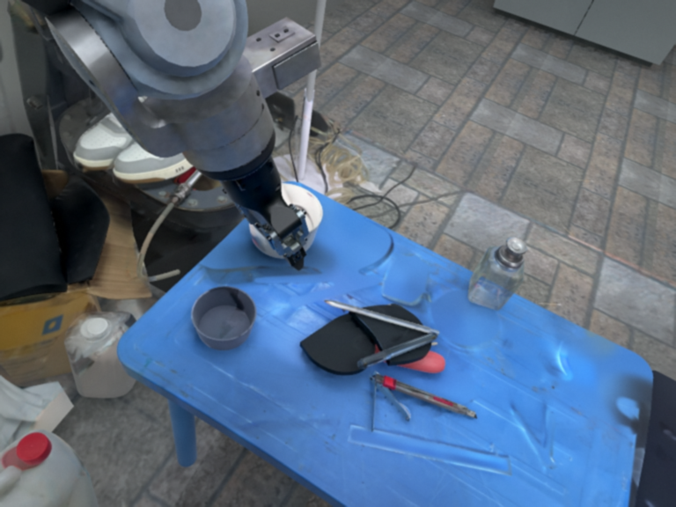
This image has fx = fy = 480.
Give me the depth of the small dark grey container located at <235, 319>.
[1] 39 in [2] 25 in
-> [2]
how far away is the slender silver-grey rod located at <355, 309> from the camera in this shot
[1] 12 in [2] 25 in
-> [2]
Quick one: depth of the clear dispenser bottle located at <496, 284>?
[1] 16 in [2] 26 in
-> [2]
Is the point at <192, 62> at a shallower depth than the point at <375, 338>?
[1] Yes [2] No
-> [1]
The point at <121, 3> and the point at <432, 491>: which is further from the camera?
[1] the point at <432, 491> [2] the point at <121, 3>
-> [1]
